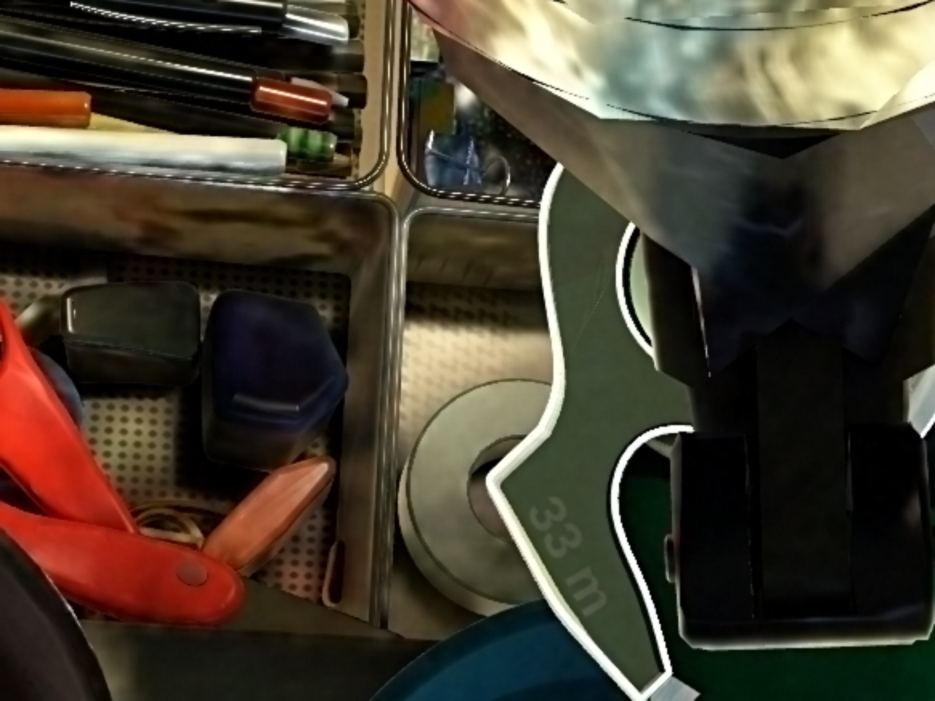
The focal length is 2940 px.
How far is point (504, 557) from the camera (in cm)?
70.6
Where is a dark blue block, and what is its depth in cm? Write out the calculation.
Pixel: (246, 382)
Edges: (254, 469), (288, 298)
Apparent span = √((288 - 254)² + (469 - 298)²) = 174 px
True span ≈ 4.3 cm
Depth = focal length · true span / apparent span = 2940 · 4.3 / 174 = 72.7 cm
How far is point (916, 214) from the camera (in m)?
0.292
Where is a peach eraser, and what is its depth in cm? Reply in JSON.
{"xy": [247, 522], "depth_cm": 69.1}
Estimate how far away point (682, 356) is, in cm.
34.9
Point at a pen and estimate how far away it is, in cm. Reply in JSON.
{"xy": [61, 47], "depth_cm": 70.6}
